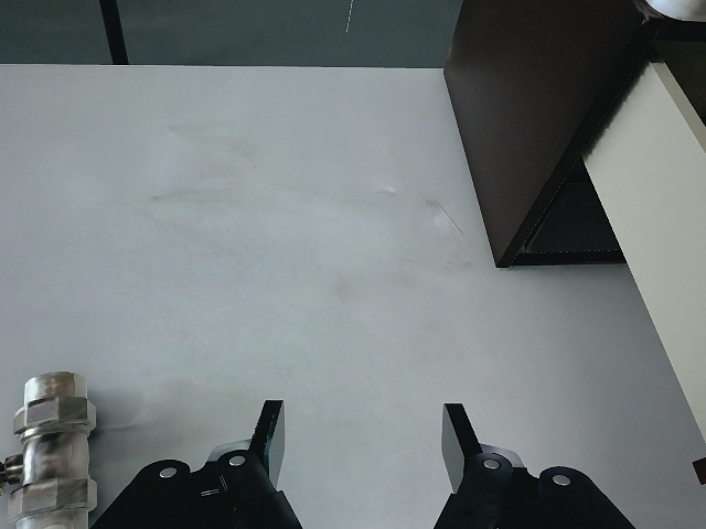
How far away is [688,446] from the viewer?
355 millimetres

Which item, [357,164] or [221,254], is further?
[357,164]

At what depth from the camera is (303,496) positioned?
0.32 meters

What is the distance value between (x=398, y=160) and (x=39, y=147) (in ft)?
1.00

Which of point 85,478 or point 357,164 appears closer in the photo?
point 85,478

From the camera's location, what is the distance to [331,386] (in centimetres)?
35.3

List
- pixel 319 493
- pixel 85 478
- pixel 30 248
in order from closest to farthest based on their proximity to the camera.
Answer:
pixel 85 478
pixel 319 493
pixel 30 248

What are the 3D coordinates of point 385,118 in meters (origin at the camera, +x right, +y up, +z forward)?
(0.031, 0.138, 0.501)

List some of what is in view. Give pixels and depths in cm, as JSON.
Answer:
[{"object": "silver metal valve", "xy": [50, 429], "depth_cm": 28.6}]

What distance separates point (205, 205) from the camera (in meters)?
0.42

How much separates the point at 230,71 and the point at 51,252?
24.3 centimetres

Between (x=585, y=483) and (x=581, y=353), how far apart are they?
0.26 metres

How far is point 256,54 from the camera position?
170.3cm

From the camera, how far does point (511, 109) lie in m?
0.38

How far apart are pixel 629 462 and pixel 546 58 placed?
26.5cm

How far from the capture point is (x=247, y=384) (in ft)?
1.14

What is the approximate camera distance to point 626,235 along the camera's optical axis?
0.928 feet

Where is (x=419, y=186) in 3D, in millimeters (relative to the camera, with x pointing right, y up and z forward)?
(58, 67, 458)
